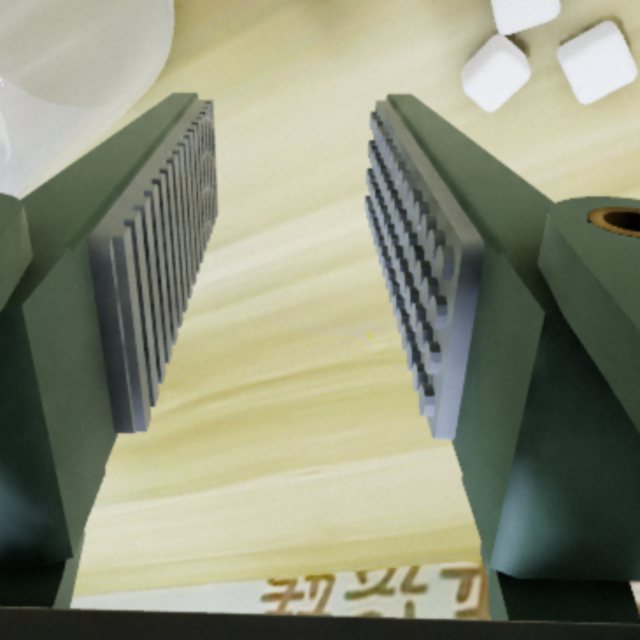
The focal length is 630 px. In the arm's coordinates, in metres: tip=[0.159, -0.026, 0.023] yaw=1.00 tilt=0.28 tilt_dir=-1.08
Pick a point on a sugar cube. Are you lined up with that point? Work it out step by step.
Sugar cube: at (593, 65)
Going straight down, the gripper lands at: (340, 2)
Error right in the picture ≈ 0.072 m
Error up in the picture ≈ -0.010 m
Picture right, in the arm's axes = (cos(yaw), sin(yaw)) = (cos(1.00), sin(1.00)) = (0.540, 0.841)
Picture up, in the arm's axes = (-sin(yaw), cos(yaw)) = (-0.841, 0.540)
Move = error right * picture right + error up * picture up = 0.072 * (0.540, 0.841) + (-0.010) * (-0.841, 0.540) = (0.047, 0.055) m
New position = tip + move = (0.159, -0.026) + (0.047, 0.055) = (0.206, 0.029) m
Length of the move = sqrt(0.047^2 + 0.055^2) = 0.072 m
Lined up (within 0.02 m)? 0.072 >= 0.02, so no
